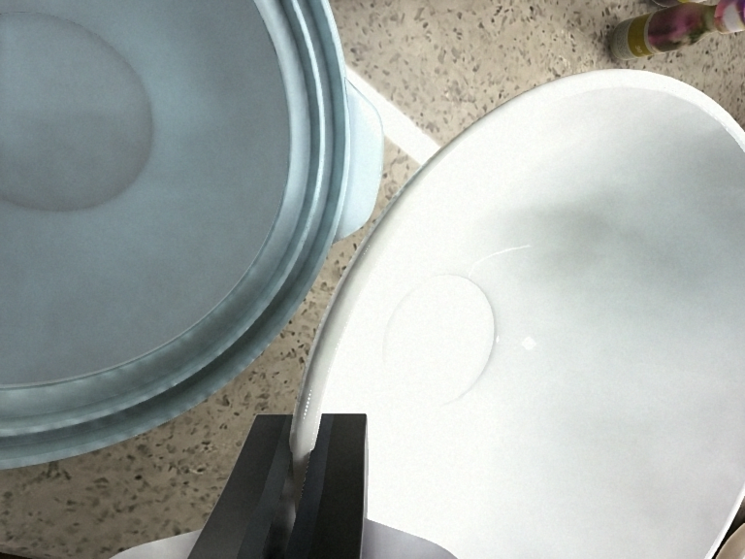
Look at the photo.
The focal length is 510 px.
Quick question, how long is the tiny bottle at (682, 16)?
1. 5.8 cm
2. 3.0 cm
1. 5.8 cm
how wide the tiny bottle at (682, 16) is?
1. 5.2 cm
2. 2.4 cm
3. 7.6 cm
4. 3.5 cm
2. 2.4 cm
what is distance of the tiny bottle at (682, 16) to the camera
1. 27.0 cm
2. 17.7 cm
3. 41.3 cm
1. 27.0 cm
